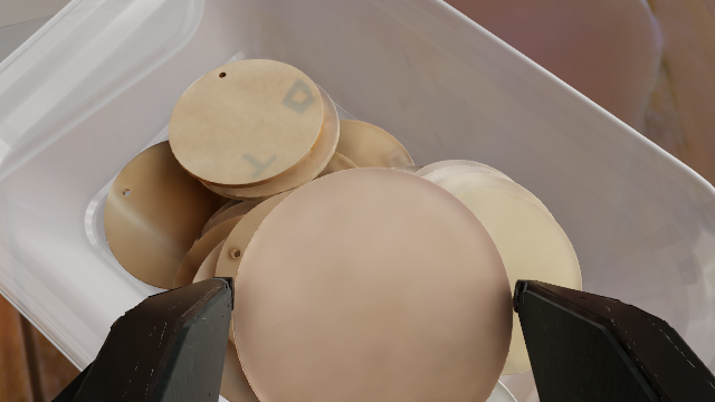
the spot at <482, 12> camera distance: 21.1 centimeters
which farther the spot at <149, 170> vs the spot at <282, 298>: the spot at <149, 170>
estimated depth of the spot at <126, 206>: 18.3 centimeters
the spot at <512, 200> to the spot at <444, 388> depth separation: 6.4 centimeters
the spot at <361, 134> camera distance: 19.2 centimeters
